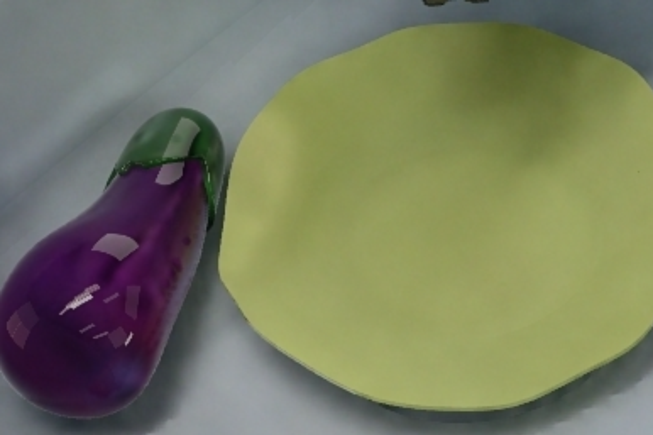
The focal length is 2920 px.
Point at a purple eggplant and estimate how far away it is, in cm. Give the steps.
Position in the image: (80, 359)
Edge pixels: (50, 231), (189, 288)
Size in the image = √((189 − 50)² + (288 − 231)²) = 150 px
True size ≈ 2.5 cm
Depth = focal length × true size ÷ size in the image = 2920 × 2.5 ÷ 150 = 48.7 cm
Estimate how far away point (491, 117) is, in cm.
51.7
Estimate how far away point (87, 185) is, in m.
0.516
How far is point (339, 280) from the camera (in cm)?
49.7
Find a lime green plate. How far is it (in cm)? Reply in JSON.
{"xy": [520, 200], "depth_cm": 50.6}
